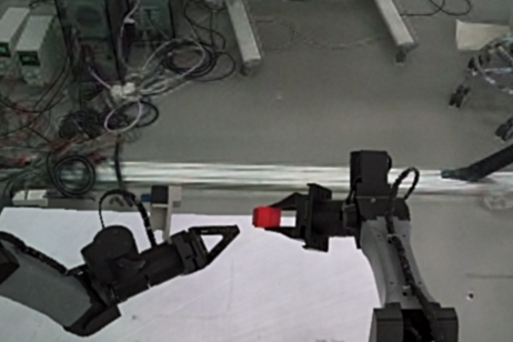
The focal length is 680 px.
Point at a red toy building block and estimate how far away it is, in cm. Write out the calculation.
Location: (262, 220)
Opposite edges: (252, 217), (280, 217)
Apparent span = 280 - 252 = 28 px
Actual span ~ 4.5 cm
Depth = focal length * actual span / apparent span = 680 * 4.5 / 28 = 109.3 cm
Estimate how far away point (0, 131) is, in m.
2.29
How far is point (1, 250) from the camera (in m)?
0.77
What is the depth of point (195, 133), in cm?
234.7
